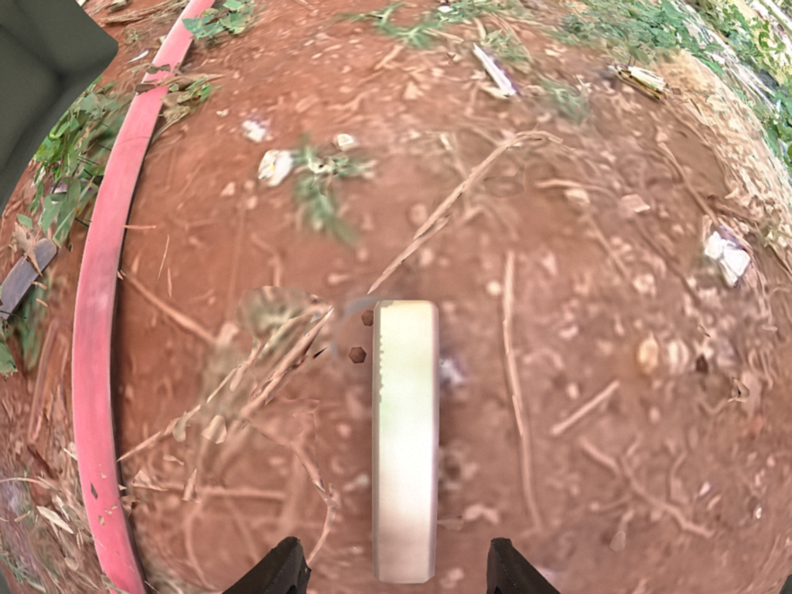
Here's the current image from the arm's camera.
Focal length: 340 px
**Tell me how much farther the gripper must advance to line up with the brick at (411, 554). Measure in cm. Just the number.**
1.6

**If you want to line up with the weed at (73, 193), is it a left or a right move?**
left

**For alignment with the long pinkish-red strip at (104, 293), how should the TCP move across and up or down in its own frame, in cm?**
left: 18.0 / up: 5.8

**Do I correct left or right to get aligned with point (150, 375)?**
left

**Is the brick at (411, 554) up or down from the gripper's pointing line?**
down

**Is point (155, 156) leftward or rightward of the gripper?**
left

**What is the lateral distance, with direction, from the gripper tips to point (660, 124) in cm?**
right: 21.0

